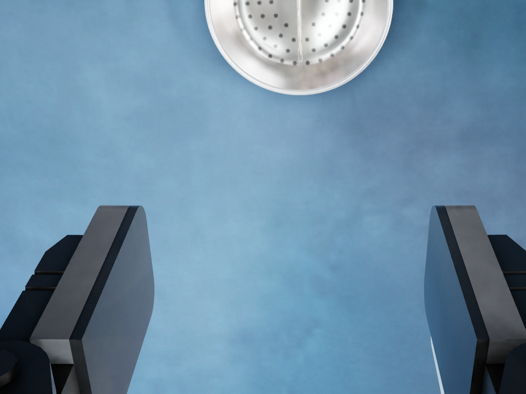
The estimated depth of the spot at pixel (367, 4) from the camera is 190 mm.
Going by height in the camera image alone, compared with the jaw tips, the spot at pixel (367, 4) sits higher.
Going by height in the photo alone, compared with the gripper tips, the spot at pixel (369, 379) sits lower.
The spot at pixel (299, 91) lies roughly 78 mm from the fingertips.
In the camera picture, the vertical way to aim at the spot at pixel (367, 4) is up.
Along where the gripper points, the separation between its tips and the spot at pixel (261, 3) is 83 mm.
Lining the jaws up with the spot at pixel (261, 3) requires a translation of 9 mm left and 22 mm up.
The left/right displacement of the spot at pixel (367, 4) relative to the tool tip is 18 mm right.
